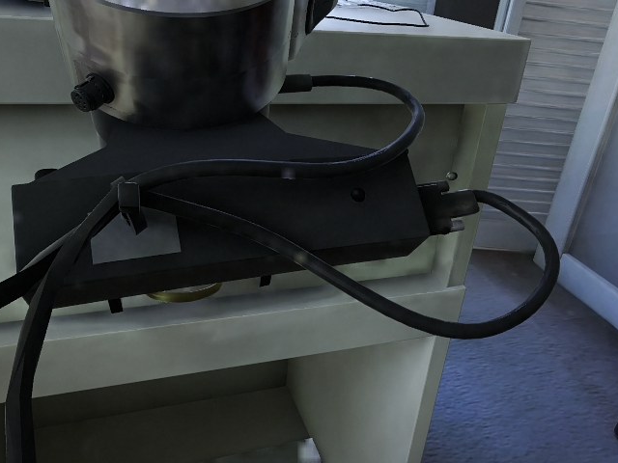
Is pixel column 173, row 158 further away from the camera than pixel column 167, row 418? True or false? false
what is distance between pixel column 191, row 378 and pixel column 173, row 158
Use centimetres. 71.6 cm
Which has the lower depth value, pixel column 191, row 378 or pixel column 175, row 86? pixel column 175, row 86
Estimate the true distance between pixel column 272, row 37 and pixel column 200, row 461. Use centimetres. 70.1 cm
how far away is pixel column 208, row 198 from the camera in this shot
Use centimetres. 18.3 cm
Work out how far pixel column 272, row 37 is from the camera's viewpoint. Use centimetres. 19.6 cm
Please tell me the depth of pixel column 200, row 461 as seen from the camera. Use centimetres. 76.7 cm
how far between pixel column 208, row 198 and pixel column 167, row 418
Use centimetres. 73.2 cm
